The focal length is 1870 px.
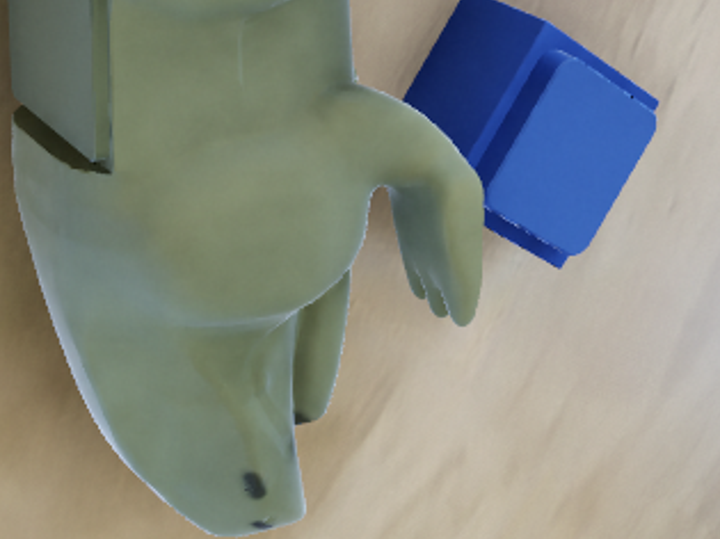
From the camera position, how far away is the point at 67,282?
243mm

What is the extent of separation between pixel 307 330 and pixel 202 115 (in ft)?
0.140

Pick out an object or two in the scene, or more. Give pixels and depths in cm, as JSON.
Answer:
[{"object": "blue toy brick", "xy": [492, 62], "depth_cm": 29.0}, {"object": "green toy dinosaur", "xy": [206, 286], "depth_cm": 23.7}]

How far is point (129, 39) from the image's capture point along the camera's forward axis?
0.223 m

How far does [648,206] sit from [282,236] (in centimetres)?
12.3

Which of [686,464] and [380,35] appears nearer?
[380,35]

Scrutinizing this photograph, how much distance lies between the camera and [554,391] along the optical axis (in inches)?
13.77

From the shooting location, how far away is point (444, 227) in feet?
0.818

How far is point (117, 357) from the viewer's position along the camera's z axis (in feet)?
0.820

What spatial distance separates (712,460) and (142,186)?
0.190 m

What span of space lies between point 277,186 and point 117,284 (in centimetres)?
2.4

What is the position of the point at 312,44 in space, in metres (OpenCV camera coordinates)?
(-0.006, -0.029, 0.239)

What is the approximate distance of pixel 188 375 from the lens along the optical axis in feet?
0.823

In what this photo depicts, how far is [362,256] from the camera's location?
30.8 centimetres

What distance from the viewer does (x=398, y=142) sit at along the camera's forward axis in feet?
0.808

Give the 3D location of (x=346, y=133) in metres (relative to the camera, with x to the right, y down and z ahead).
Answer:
(-0.002, -0.018, 0.242)
